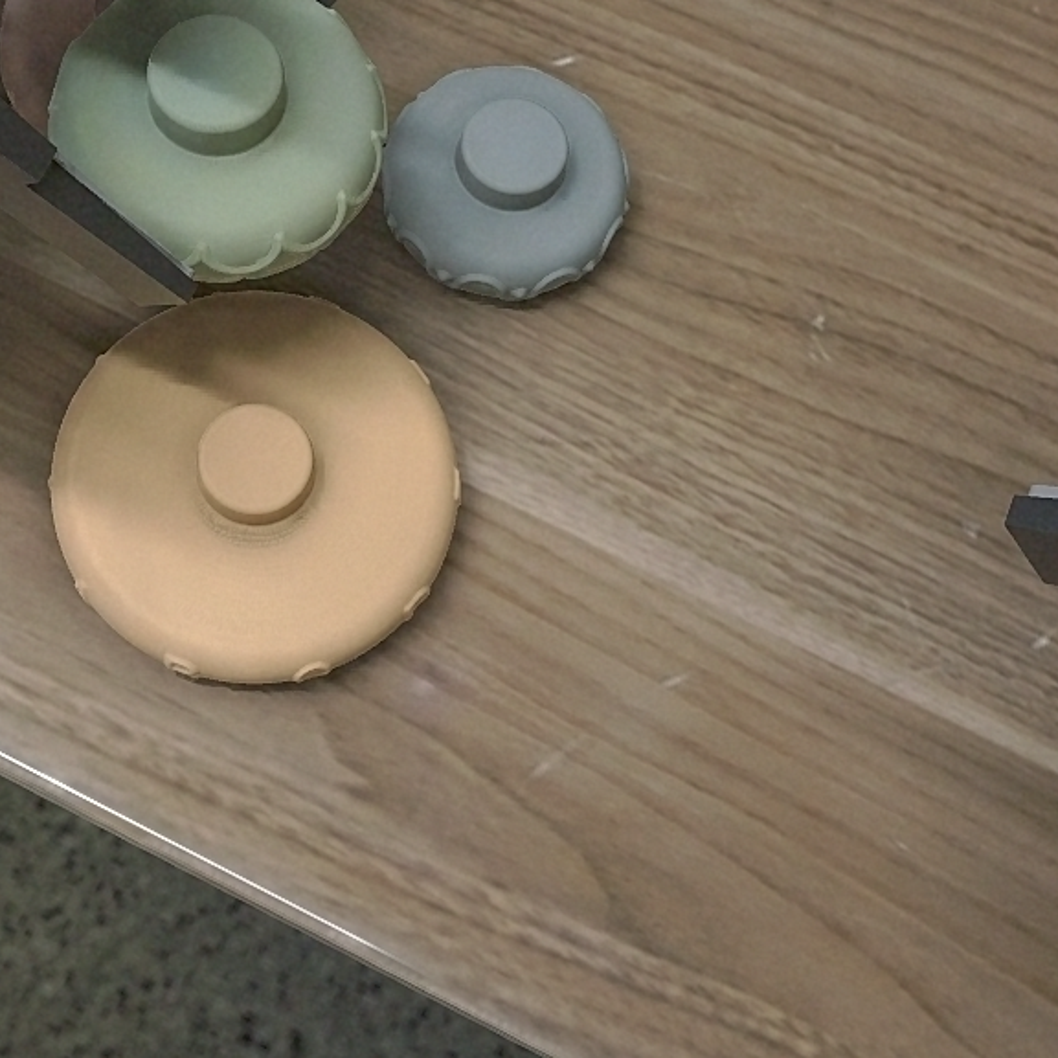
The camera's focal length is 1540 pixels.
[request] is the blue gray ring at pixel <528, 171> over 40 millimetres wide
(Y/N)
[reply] Y
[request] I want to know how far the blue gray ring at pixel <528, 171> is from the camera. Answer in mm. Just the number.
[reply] 360
